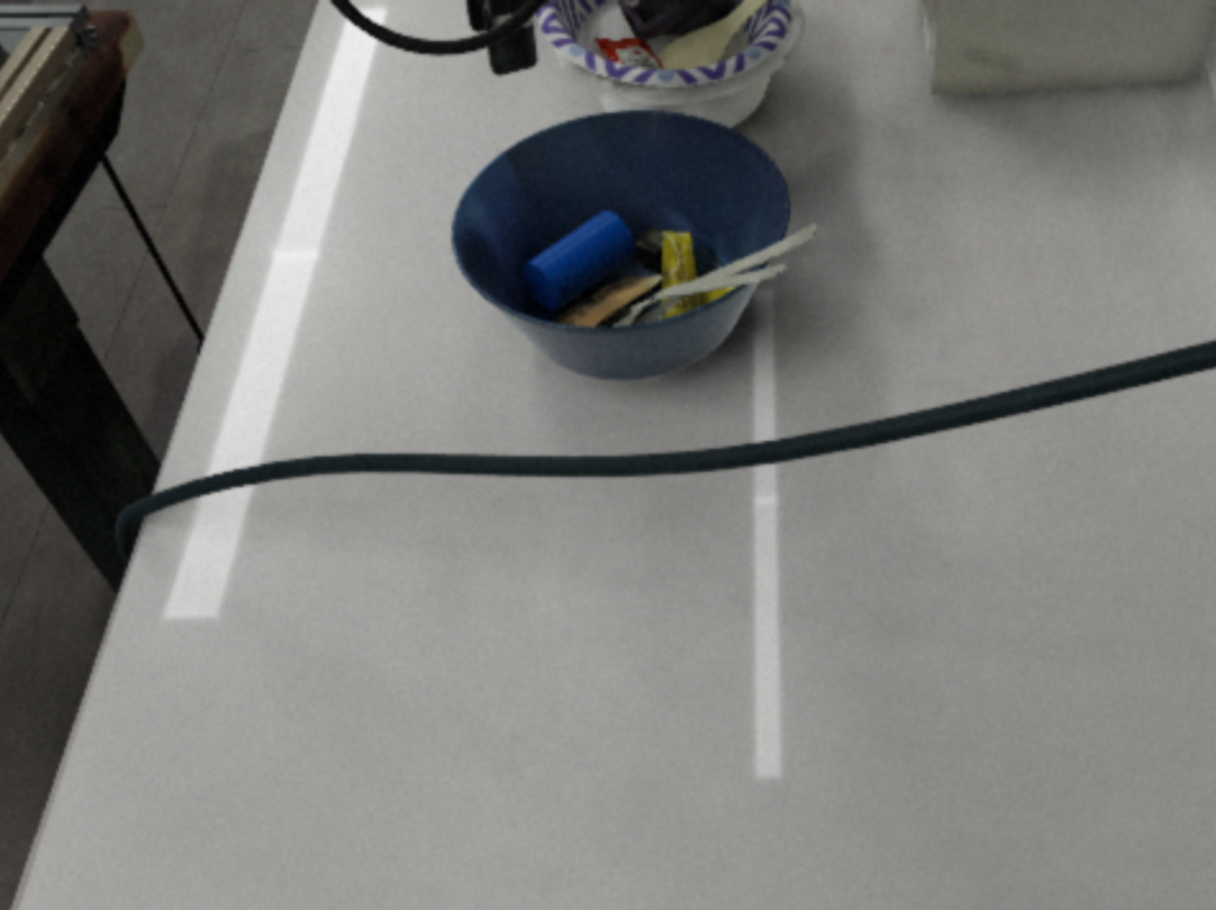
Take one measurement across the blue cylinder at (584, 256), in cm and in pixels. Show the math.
Real size ≈ 6.6 cm
Opposite edges: (531, 294), (628, 225)
Size in pixels = √((628 − 531)² + (294 − 225)²) = 119 px
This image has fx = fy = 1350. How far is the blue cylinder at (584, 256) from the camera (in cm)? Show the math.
Distance = focal length × real size ÷ size in pixels = 1350 × 6.6 ÷ 119 = 74.9 cm
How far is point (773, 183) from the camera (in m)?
0.705
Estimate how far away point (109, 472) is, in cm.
129.9
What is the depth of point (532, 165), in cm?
74.5
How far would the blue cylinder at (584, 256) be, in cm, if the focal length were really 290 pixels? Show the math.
Distance = focal length × real size ÷ size in pixels = 290 × 6.6 ÷ 119 = 16.1 cm
